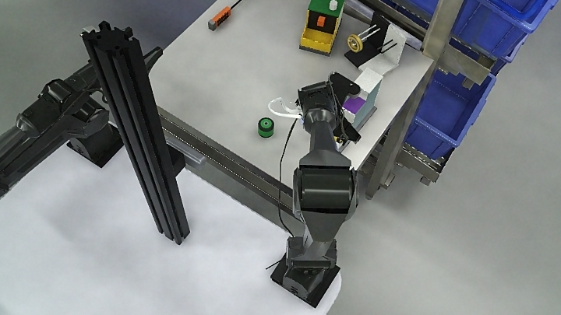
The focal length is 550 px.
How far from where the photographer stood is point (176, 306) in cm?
115.4

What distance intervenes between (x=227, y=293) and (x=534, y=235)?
4.669ft

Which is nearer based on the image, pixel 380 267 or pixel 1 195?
pixel 1 195

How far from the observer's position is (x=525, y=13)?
4.425 ft

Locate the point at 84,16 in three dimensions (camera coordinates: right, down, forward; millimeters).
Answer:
(-911, -655, 2561)

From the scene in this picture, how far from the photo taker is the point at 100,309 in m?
1.15

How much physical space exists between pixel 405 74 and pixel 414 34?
0.527 ft

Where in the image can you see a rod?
(217, 19)

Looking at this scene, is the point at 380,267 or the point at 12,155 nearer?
the point at 12,155

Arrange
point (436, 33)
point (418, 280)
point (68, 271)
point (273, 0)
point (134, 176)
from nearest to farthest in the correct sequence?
point (68, 271)
point (134, 176)
point (436, 33)
point (273, 0)
point (418, 280)

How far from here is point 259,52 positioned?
1.45 metres

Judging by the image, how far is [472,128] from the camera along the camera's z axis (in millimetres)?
2329

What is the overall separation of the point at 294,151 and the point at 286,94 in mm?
168

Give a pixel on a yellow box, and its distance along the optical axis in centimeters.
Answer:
[329,26], 143.6 centimeters

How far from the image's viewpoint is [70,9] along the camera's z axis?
101.58 inches

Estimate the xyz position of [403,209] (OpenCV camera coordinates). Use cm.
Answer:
(47.6, 20.3, 212.3)

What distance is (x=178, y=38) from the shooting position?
1.47 m

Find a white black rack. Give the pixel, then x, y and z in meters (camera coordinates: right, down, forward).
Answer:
[382, 36], at (0.262, -0.313, 1.413)

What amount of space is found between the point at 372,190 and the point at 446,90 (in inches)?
19.23

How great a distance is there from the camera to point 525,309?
1944 millimetres
